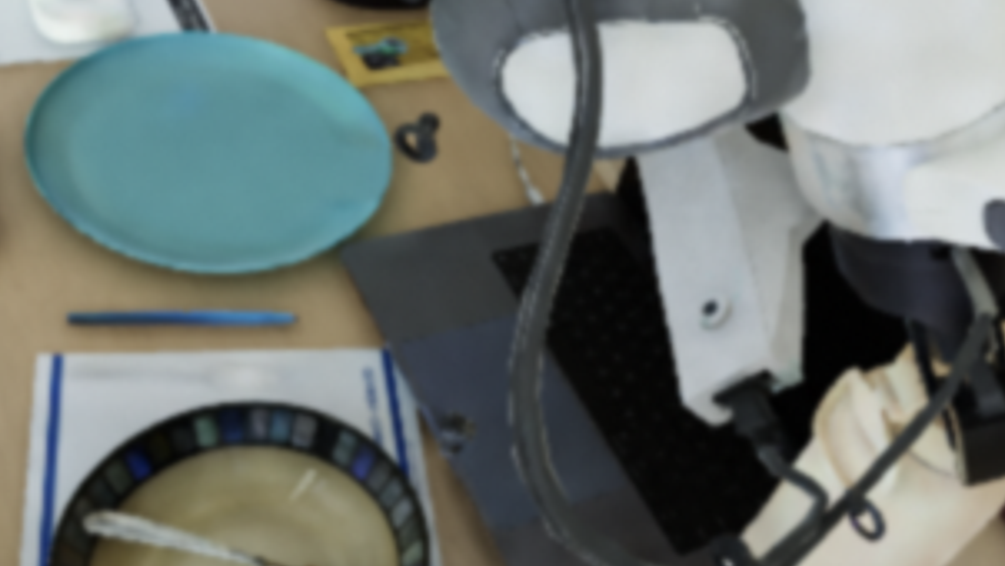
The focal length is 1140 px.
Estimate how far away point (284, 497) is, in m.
0.70
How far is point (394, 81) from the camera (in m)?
1.00
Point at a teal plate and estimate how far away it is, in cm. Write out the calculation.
Pixel: (141, 158)
Edge pixels: (24, 151), (391, 151)
Apparent size = 391 - 24 = 367 px
Physical size ≈ 26.7 cm
Depth = focal length * physical size / apparent size = 1140 * 26.7 / 367 = 82.9 cm
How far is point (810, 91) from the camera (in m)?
0.34
